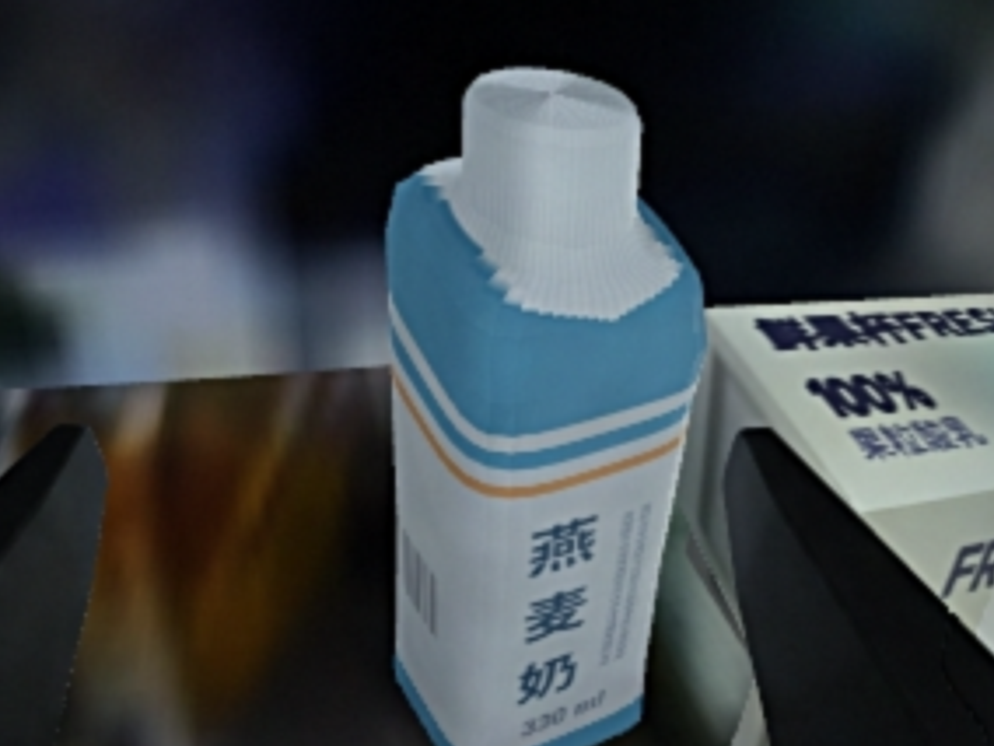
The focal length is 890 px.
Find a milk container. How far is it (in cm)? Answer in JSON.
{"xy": [558, 397], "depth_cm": 14.4}
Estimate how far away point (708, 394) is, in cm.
18.4
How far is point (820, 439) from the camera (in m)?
0.138
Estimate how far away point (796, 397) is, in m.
0.151
